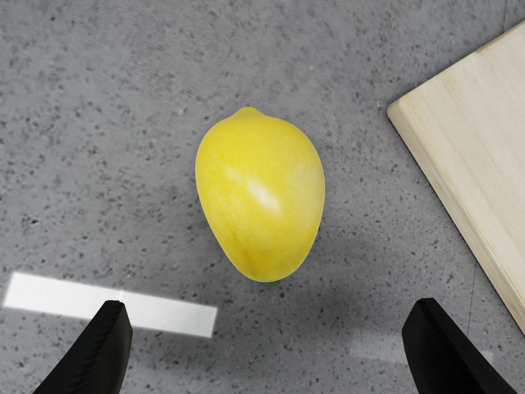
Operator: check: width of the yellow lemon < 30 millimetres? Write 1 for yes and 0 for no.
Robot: 0
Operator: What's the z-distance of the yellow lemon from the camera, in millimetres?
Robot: approximately 137 millimetres
